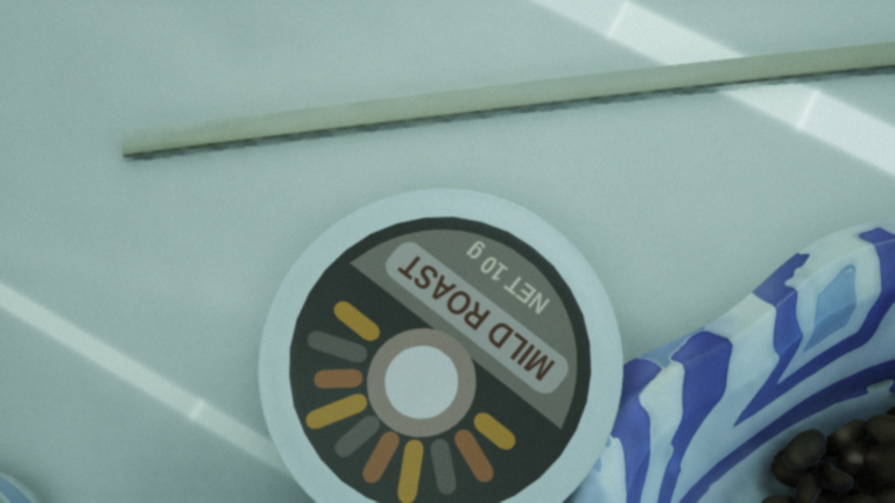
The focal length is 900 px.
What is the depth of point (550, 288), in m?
0.129
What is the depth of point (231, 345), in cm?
17.5
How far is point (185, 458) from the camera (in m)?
0.170
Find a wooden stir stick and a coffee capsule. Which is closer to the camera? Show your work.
Wooden stir stick: at (705, 70), depth ≈ 18.5 cm
Coffee capsule: at (443, 345), depth ≈ 12.6 cm
Depths: 12.6 < 18.5
Closer: coffee capsule
